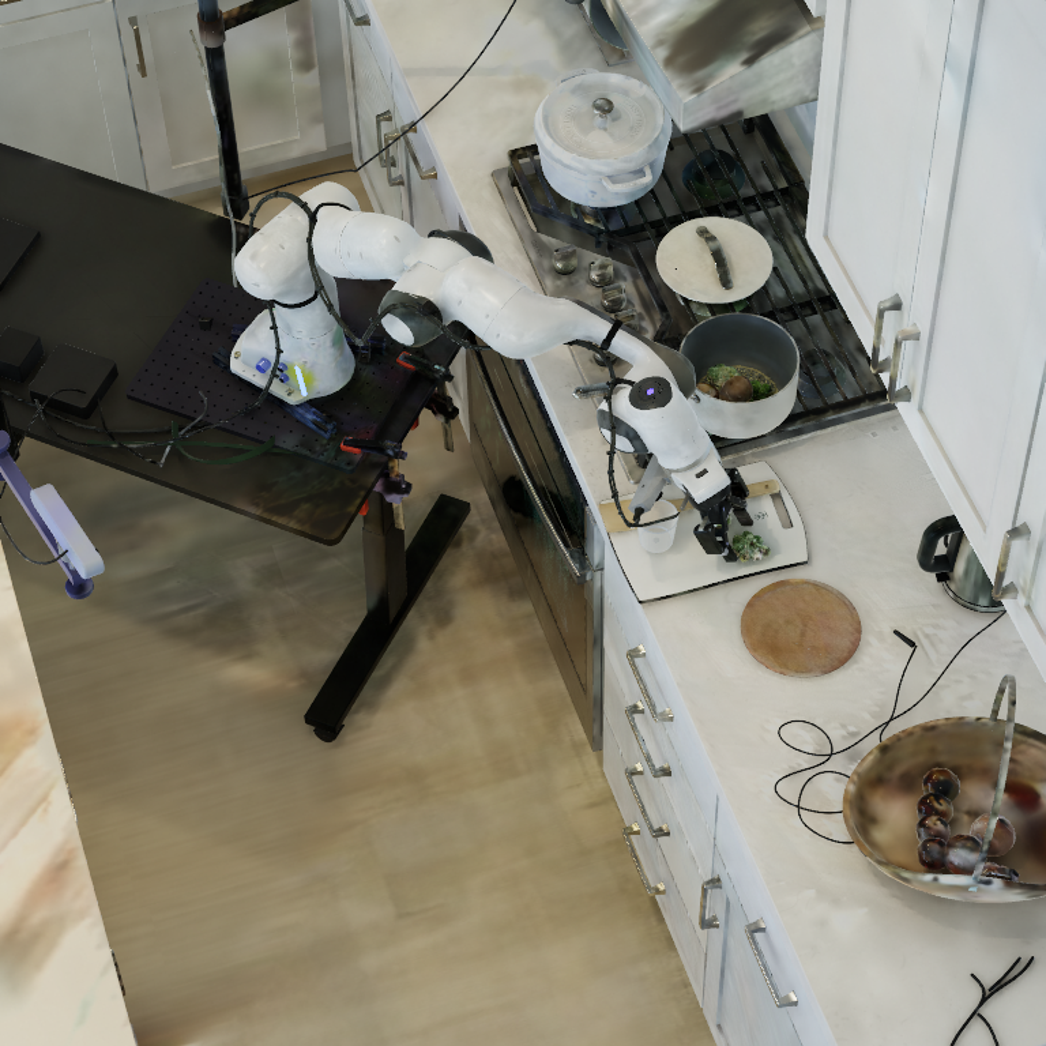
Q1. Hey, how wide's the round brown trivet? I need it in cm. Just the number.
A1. 19

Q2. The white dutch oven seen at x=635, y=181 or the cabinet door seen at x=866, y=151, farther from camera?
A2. white dutch oven

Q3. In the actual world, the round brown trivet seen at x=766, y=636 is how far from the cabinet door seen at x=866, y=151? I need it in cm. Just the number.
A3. 89

